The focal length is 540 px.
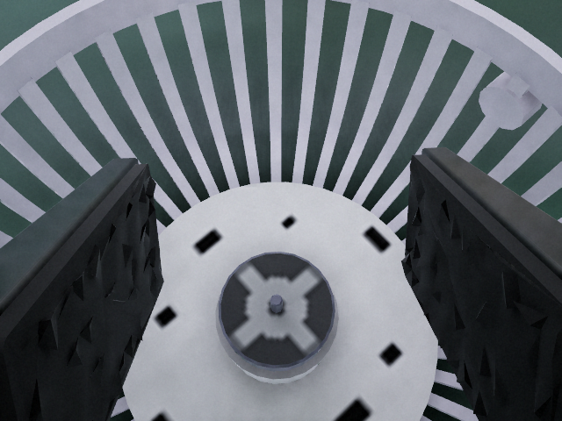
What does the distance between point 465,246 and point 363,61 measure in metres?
0.138

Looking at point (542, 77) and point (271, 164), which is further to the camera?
point (271, 164)

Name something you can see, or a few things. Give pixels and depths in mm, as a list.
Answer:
- white fan housing (237,283): 119 mm

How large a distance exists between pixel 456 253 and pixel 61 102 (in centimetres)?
15.6

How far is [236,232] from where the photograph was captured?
15.7cm

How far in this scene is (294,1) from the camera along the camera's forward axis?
197mm

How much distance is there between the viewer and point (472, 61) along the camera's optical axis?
131 mm

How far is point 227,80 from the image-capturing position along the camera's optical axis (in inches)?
7.28

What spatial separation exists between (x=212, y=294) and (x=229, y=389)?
2.6 centimetres

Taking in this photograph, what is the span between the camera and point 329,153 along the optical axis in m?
0.169

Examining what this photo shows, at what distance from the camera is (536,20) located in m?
0.194

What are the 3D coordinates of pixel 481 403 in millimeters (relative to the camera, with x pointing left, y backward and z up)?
(-22, -59, -21)

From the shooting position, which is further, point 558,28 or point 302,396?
point 558,28

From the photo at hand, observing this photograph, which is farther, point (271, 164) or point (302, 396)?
point (271, 164)

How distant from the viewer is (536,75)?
0.120 metres

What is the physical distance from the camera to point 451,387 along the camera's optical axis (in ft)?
0.485

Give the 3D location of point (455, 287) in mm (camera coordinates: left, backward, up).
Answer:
(-22, -67, -10)

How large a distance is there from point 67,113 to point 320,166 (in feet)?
0.284
